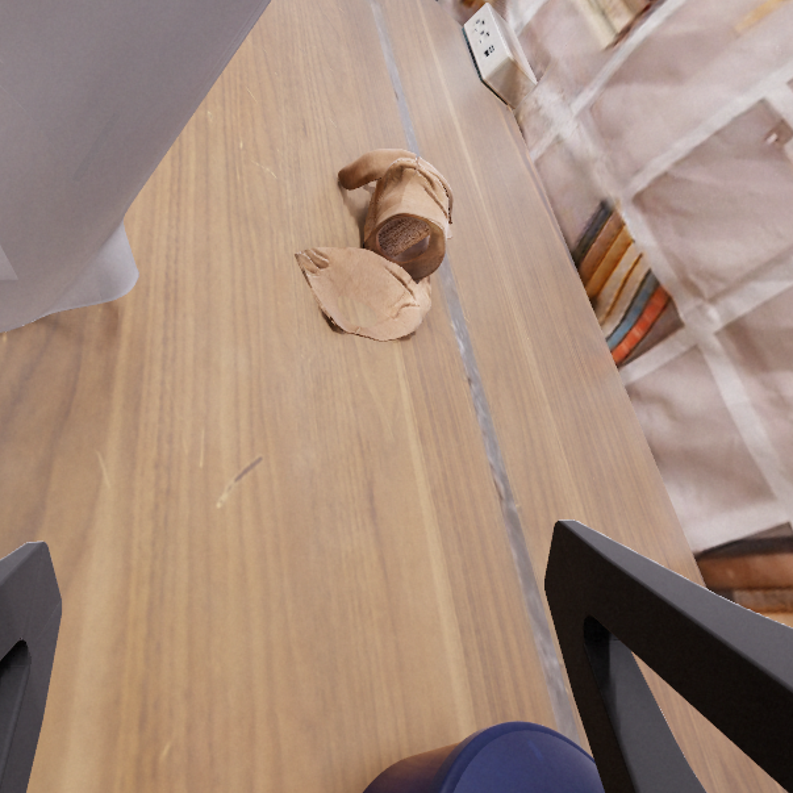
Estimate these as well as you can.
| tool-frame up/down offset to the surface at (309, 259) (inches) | 2.1 down |
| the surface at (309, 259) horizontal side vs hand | right |
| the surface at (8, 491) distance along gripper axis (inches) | 3.9 |
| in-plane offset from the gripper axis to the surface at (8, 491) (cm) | 8.8 to the left; 5.7 down |
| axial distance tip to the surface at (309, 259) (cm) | 31.5 |
